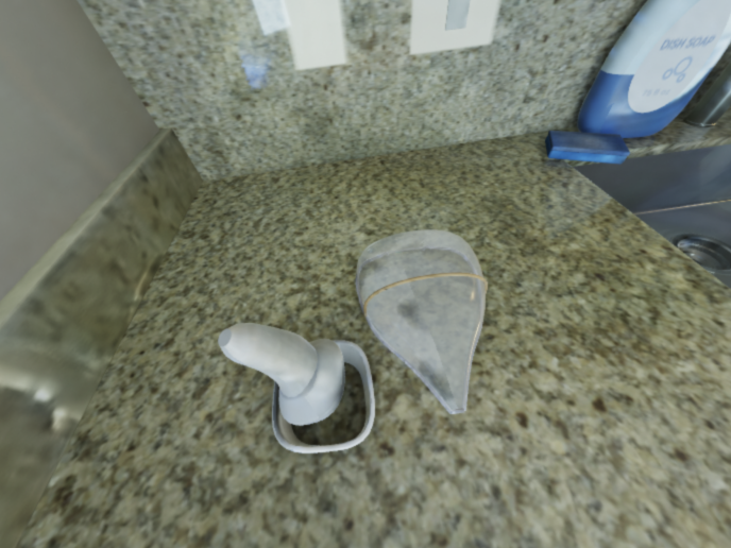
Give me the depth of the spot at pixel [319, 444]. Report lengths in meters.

0.223 m

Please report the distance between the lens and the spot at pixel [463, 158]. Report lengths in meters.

0.492 m

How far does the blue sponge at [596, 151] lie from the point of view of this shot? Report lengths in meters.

0.440 m

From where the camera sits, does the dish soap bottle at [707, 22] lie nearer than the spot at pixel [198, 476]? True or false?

False

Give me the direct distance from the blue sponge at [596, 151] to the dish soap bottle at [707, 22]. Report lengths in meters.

0.190 m

